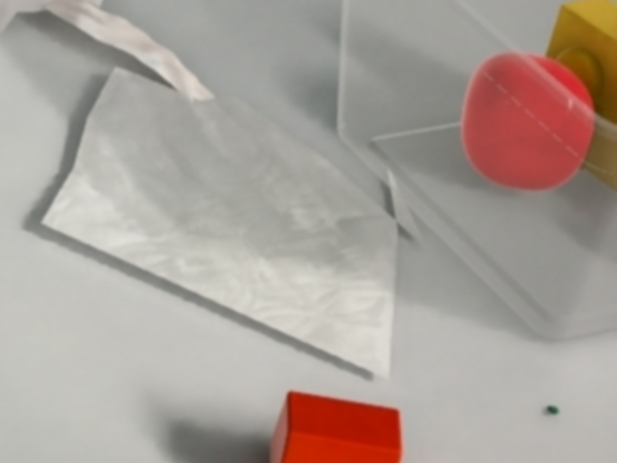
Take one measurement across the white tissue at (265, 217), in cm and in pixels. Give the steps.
Actual size ~ 14.3 cm
Edge pixels: (83, 135), (396, 276)
Apparent size = sqrt((396 - 83)**2 + (276 - 135)**2) = 343 px
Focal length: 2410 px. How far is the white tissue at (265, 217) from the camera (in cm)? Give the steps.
Distance = focal length * actual size / apparent size = 2410 * 14.3 / 343 = 100.5 cm
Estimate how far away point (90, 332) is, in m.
0.90
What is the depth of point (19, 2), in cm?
107.8
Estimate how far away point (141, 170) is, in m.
0.99
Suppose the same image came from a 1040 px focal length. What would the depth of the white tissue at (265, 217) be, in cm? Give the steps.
Distance = focal length * actual size / apparent size = 1040 * 14.3 / 343 = 43.4 cm
